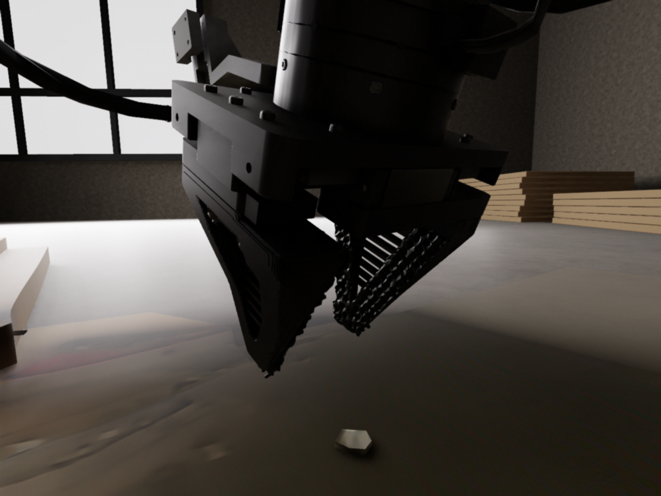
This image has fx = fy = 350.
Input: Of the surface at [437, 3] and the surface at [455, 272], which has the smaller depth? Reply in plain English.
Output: The nearer one is the surface at [437, 3].
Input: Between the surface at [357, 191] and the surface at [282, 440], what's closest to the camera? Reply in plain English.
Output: Closer: the surface at [357, 191]
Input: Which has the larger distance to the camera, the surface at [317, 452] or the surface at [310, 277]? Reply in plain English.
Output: the surface at [317, 452]
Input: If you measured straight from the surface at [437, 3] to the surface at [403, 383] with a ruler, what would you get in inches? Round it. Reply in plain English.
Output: Straight line: 9 in.
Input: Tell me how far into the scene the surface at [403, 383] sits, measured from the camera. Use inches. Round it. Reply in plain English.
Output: Somewhere near 9 in.
